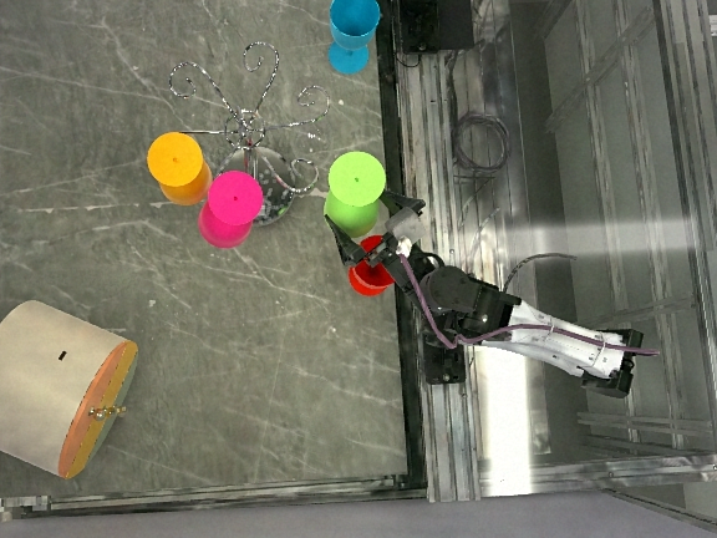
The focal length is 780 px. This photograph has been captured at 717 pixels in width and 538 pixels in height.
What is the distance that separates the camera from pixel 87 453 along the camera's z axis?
122.5 centimetres

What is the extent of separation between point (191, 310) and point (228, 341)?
0.09 metres

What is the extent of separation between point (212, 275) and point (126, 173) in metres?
0.25

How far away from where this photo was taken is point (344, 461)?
1355mm

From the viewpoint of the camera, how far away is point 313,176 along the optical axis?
1.43 m

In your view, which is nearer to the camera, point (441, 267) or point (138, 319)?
point (441, 267)

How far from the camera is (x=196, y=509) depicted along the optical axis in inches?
53.51

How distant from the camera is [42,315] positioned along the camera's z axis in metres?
1.15

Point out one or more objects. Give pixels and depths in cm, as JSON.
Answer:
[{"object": "silver wine glass rack", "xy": [278, 188], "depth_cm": 139.6}, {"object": "cream cylindrical container", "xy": [37, 410], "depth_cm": 108.4}, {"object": "green wine glass", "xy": [347, 187], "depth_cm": 103.1}, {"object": "pink wine glass", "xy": [235, 222], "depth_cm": 106.0}, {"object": "yellow-orange wine glass", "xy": [171, 167], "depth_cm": 106.6}, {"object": "blue wine glass", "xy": [349, 57], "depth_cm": 145.6}]

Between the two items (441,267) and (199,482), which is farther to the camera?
(199,482)

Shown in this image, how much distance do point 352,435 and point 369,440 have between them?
2.9 cm

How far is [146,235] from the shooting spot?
1386 millimetres

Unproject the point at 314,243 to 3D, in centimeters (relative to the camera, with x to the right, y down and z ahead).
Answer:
(-8.0, -4.6, 140.7)

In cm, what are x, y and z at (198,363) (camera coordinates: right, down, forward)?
(-28.1, 16.5, 136.0)

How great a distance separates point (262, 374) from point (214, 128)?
457 millimetres

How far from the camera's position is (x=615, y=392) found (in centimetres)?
116.9

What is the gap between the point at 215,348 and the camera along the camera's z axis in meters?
1.37

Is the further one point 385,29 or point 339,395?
point 385,29
